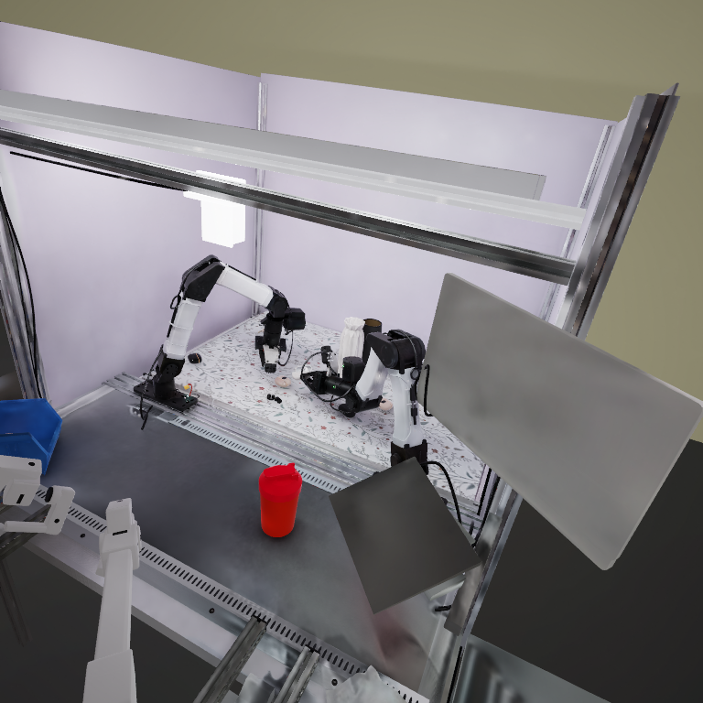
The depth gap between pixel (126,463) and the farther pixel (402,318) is 2.3 feet.
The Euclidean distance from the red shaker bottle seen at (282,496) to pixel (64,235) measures 3.0 feet.
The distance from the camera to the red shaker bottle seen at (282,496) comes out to 3.2 feet.
